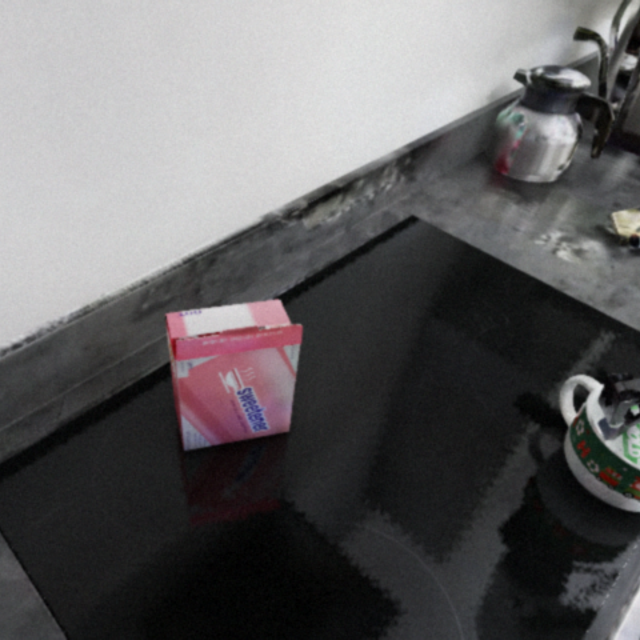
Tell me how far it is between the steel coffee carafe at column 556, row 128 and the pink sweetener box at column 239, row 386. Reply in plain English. Around 34.2in, point to point.
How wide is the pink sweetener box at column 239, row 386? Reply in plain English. Approximately 5.0in.
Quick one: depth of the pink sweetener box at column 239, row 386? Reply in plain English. Roughly 22.3in.
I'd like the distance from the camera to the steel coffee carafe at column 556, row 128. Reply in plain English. I'd say 41.3in.
